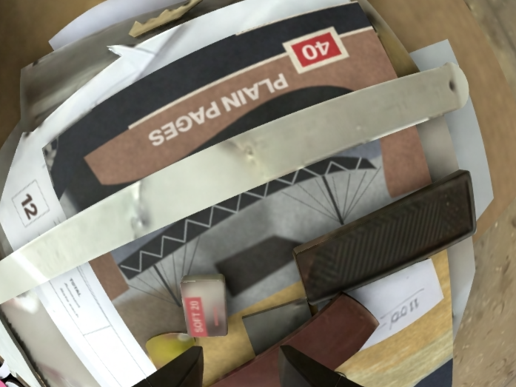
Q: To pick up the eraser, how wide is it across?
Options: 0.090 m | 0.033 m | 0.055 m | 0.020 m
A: 0.020 m
